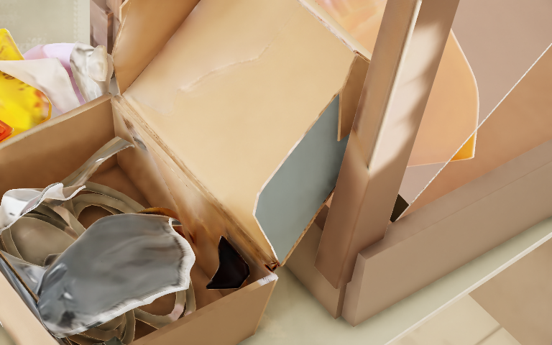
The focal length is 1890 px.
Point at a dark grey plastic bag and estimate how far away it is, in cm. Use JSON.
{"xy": [111, 269], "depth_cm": 161.8}
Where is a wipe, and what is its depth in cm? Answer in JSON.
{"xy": [38, 72], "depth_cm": 187.5}
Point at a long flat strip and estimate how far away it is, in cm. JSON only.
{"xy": [84, 170], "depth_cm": 177.4}
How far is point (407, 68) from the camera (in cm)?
150.1
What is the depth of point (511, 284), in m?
2.35
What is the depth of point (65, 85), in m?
1.87
